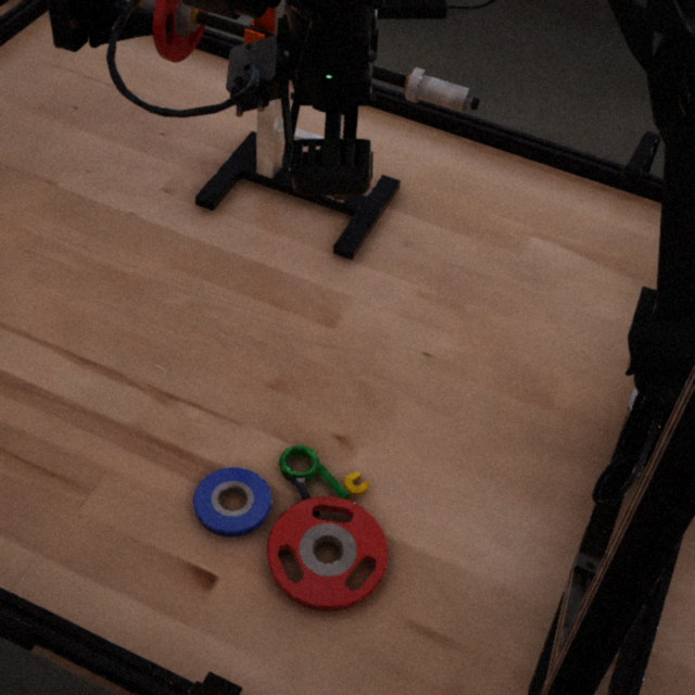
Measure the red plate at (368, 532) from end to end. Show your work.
Physical span ≈ 9.5 cm
Endpoints: (267, 553), (387, 553)
Span in the image = 387 - 267 = 120 px
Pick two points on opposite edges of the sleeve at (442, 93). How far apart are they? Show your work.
Physical span ≈ 5.3 cm
Endpoints: (408, 82), (464, 101)
Span in the image = sqrt((464 - 408)^2 + (101 - 82)^2) = 59 px
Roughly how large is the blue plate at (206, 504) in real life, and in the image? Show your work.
Physical span ≈ 6.3 cm
Endpoints: (193, 502), (271, 502)
Span in the image = 271 - 193 = 78 px
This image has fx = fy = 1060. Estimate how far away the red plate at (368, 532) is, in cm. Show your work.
Distance = focal length * physical span / span in the image = 1060 * 9.5 / 120 = 83.9 cm
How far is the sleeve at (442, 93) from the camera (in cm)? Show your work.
Distance = focal length * physical span / span in the image = 1060 * 5.3 / 59 = 95.2 cm
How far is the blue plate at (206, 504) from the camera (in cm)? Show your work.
Distance = focal length * physical span / span in the image = 1060 * 6.3 / 78 = 85.6 cm
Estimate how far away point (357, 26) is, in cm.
72.4
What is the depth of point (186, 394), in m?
0.951
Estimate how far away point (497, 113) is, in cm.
268.8
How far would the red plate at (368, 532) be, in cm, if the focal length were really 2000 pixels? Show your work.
Distance = focal length * physical span / span in the image = 2000 * 9.5 / 120 = 158.3 cm
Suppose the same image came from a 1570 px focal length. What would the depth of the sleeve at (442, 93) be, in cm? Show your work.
Distance = focal length * physical span / span in the image = 1570 * 5.3 / 59 = 141.0 cm
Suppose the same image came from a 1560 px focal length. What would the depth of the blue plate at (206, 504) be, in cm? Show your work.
Distance = focal length * physical span / span in the image = 1560 * 6.3 / 78 = 126.0 cm
